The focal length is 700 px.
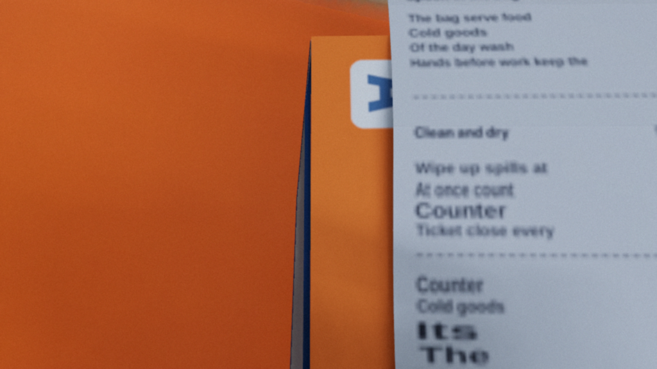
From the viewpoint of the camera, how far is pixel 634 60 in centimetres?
17.3

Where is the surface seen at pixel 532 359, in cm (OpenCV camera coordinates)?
(4.3, 3.7, 14.6)

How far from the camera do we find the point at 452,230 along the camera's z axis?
0.511 feet

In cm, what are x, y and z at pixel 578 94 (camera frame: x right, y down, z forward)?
(6.0, -2.2, 16.8)

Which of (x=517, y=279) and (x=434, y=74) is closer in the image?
(x=517, y=279)

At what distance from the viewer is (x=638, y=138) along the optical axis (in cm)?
16.3

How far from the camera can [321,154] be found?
6.60 inches

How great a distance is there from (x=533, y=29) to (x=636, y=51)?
0.026 m

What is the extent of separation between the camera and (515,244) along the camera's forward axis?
154 mm

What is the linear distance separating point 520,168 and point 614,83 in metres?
0.034

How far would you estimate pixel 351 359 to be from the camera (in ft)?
0.490

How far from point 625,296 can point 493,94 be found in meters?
0.055

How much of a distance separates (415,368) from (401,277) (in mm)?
19

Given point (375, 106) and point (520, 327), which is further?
point (375, 106)

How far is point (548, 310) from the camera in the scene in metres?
0.149

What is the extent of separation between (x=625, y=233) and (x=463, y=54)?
0.057 metres

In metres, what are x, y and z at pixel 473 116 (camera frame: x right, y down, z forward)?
(0.034, -0.016, 0.166)

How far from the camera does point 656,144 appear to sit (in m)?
0.162

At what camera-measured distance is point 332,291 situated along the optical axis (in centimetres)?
15.5

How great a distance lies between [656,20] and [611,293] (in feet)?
0.249

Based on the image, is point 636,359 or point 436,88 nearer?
point 636,359
